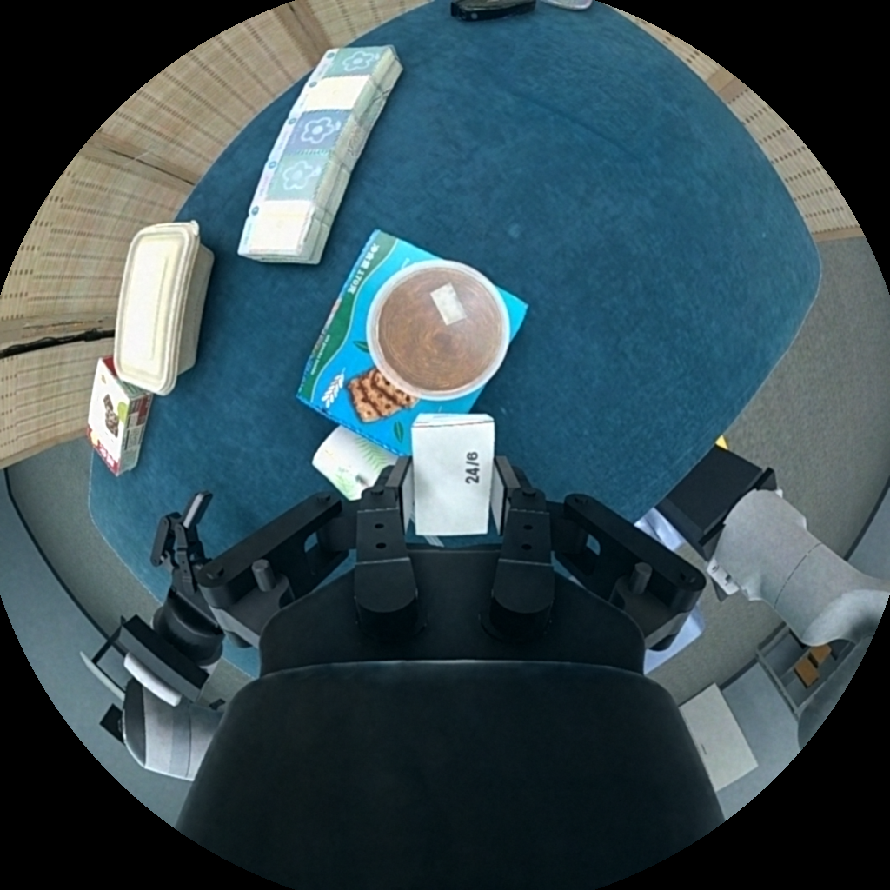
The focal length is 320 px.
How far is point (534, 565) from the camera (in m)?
0.064
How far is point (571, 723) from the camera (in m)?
0.018
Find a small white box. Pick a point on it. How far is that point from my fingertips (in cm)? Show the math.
Where the fingertips would meet: pixel (452, 479), depth ≈ 15.2 cm
Small white box: pixel (466, 443), depth ≈ 14.5 cm
Forward = object depth - fingertip depth = 14.5 - 15.2 = -0.7 cm
Right of the fingertips ≈ 0.6 cm
Down from the fingertips ≈ -1.7 cm
Total distance = √(forward² + right² + down²) = √((-0.7)² + 0.6² + (-1.7)²) = 1.9 cm
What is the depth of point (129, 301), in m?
0.207
